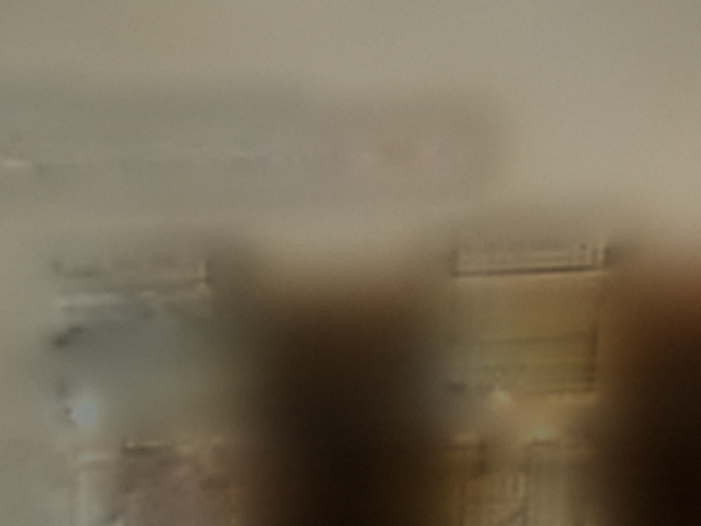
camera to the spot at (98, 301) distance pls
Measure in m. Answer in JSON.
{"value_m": 3.41}
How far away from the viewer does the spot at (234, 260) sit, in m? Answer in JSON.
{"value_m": 3.41}
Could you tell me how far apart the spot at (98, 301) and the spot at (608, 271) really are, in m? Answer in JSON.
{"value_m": 0.67}
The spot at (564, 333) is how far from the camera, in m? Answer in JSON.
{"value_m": 3.52}
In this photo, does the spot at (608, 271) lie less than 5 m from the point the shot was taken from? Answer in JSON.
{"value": true}
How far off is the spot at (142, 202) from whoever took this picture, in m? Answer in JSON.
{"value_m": 3.35}
